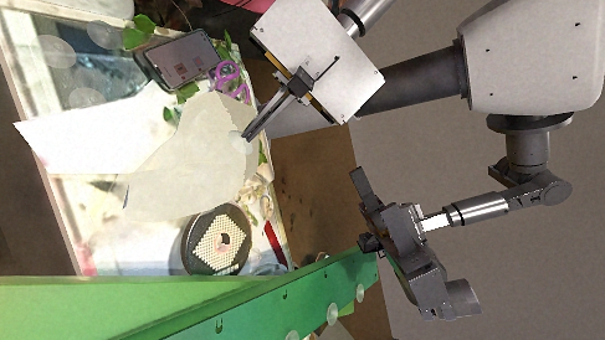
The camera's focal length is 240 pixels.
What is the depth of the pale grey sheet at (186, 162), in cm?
41.3
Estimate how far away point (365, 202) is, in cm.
42.3
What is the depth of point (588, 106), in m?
0.551
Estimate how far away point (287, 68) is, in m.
0.298
